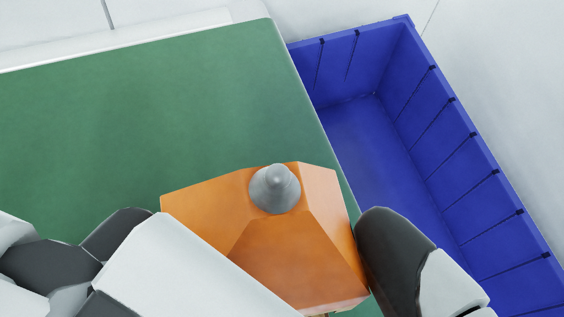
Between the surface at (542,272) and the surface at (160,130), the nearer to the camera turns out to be the surface at (160,130).
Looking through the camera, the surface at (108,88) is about 367 mm away.
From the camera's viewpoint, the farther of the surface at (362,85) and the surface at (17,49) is the surface at (362,85).
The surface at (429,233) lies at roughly 535 mm from the camera.
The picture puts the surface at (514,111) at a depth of 473 mm.
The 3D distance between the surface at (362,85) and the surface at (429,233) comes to 201 mm.
